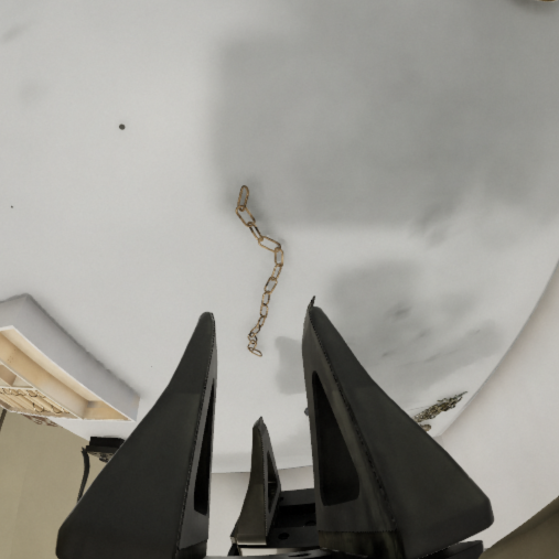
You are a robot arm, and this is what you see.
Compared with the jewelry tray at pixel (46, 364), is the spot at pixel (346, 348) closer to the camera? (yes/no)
Yes.
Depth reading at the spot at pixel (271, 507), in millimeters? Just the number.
166
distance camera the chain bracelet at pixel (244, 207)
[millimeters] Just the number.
130
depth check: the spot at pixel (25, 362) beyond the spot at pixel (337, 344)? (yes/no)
Yes.
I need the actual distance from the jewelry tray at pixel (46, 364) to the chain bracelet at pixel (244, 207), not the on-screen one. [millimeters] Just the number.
236
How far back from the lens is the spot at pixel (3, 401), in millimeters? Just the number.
278
